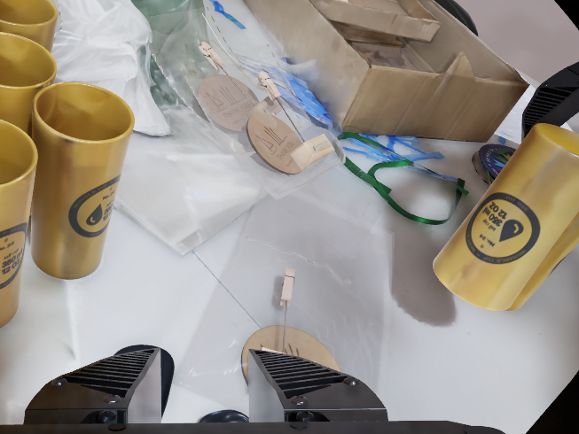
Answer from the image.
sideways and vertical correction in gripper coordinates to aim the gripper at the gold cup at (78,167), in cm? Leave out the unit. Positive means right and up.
(-7.8, 8.6)
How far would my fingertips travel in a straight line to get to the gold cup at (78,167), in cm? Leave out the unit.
22.0
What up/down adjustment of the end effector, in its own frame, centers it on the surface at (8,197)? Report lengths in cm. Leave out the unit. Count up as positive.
6.6
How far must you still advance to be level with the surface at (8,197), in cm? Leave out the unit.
13.6
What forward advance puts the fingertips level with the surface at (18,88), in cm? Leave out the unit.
19.5
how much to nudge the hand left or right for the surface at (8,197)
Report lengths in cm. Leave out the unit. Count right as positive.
-10.6
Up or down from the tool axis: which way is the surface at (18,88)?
up
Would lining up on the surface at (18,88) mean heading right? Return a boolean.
false
